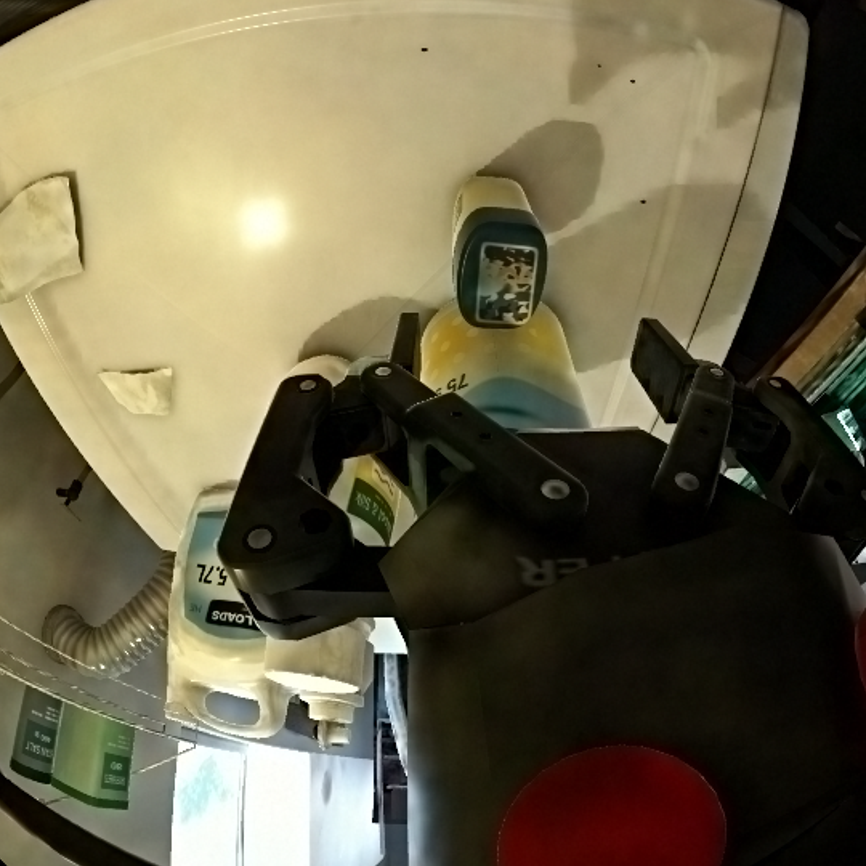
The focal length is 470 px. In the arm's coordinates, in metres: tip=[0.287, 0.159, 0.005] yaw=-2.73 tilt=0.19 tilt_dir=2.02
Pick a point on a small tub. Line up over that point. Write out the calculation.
Small tub: at (469, 202)
Where the gripper would land: (511, 258)
Gap right in the image ≈ -0.019 m
Gap up in the image ≈ 0.013 m
Image right, in the arm's axes = (cos(yaw), sin(yaw)) = (cos(-2.73), sin(-2.73)) = (-0.916, -0.400)
Image up, in the arm's axes = (-sin(yaw), cos(yaw)) = (0.400, -0.916)
Move = gap right × image right + gap up × image up = -0.019 × (-0.916, -0.400) + 0.013 × (0.400, -0.916) = (0.023, -0.004) m
New position = tip + move = (0.287, 0.159) + (0.023, -0.004) = (0.310, 0.155) m
Distance to move = √(0.023² + (-0.004)²) = 0.023 m
Lined up to begin with (within 0.02 m)? 0.023 ≥ 0.02, so no
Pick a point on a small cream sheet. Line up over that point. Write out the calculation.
Small cream sheet: at (137, 401)
Where the gripper would land: (511, 258)
Gap right in the image ≈ -0.317 m
Gap up in the image ≈ -0.174 m
Image right, in the arm's axes = (cos(yaw), sin(yaw)) = (cos(-2.73), sin(-2.73)) = (-0.916, -0.400)
Image up, in the arm's axes = (-sin(yaw), cos(yaw)) = (0.400, -0.916)
Move = gap right × image right + gap up × image up = -0.317 × (-0.916, -0.400) + (-0.174) × (0.400, -0.916) = (0.221, 0.286) m
New position = tip + move = (0.287, 0.159) + (0.221, 0.286) = (0.508, 0.445) m
Distance to move = √(0.221² + 0.286²) = 0.361 m
Lined up to begin with (within 0.02 m)? 0.361 ≥ 0.02, so no
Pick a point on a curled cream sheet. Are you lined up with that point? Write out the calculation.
Curled cream sheet: at (47, 246)
Where the gripper would land: (511, 258)
Gap right in the image ≈ -0.333 m
Gap up in the image ≈ -0.004 m
Image right, in the arm's axes = (cos(yaw), sin(yaw)) = (cos(-2.73), sin(-2.73)) = (-0.916, -0.400)
Image up, in the arm's axes = (-sin(yaw), cos(yaw)) = (0.400, -0.916)
Move = gap right × image right + gap up × image up = -0.333 × (-0.916, -0.400) + (-0.004) × (0.400, -0.916) = (0.303, 0.137) m
New position = tip + move = (0.287, 0.159) + (0.303, 0.137) = (0.590, 0.296) m
Distance to move = √(0.303² + 0.137²) = 0.333 m
Lined up (within 0.02 m)? 0.333 ≥ 0.02, so no
